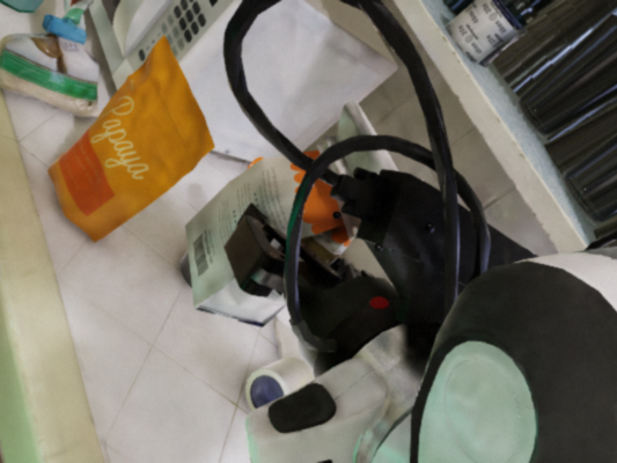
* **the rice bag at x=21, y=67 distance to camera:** 23.3 inches.
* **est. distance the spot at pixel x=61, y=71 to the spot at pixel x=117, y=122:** 4.8 inches.
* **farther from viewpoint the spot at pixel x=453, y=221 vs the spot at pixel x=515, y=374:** The spot at pixel x=453, y=221.
